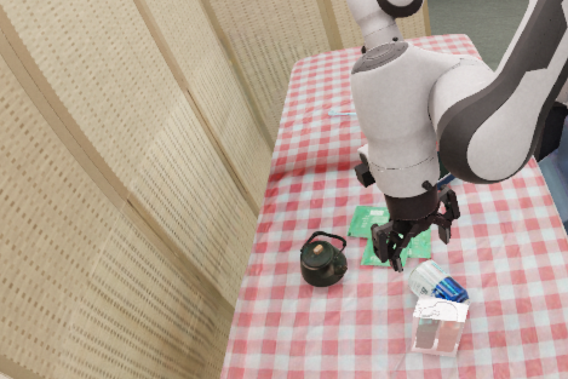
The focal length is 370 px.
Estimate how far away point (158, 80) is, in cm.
101.1
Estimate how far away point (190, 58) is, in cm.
123.3
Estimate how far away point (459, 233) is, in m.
0.722
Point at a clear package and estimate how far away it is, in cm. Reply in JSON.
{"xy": [443, 339], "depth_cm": 50.4}
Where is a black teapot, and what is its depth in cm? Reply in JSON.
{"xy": [336, 265], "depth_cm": 70.2}
